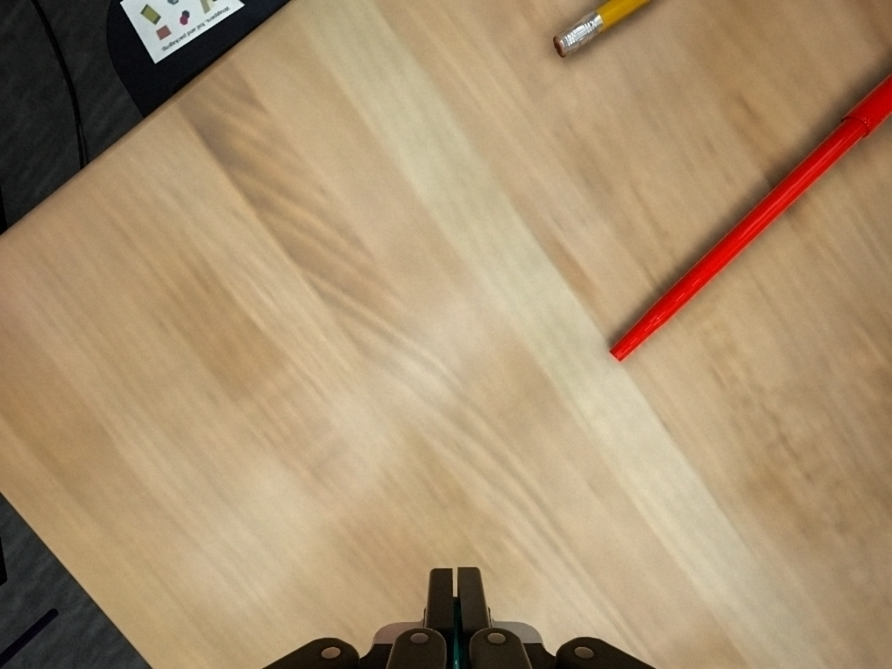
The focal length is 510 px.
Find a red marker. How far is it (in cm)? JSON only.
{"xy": [742, 239], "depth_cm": 18.0}
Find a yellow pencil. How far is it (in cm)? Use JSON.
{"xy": [587, 26], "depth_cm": 17.3}
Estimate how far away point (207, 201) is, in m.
0.19
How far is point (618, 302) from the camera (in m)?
0.19
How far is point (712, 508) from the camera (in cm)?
20.4
